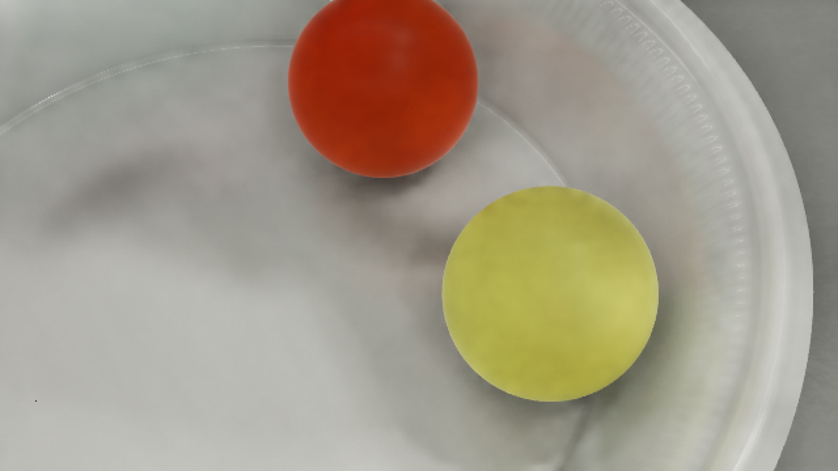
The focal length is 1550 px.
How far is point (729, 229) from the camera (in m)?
0.292
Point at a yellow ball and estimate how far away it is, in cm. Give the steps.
Pixel: (567, 309)
Opposite edges: (442, 293), (658, 293)
Size in the image = 658 − 442 = 216 px
Actual size ≈ 3.9 cm
Depth = focal length × actual size / size in the image = 1550 × 3.9 / 216 = 28.0 cm
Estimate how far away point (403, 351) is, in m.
0.307
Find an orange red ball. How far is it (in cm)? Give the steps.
Pixel: (418, 69)
Opposite edges: (288, 88), (477, 88)
Size in the image = 477 − 288 = 189 px
Actual size ≈ 3.9 cm
Depth = focal length × actual size / size in the image = 1550 × 3.9 / 189 = 32.0 cm
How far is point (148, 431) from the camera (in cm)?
29.9
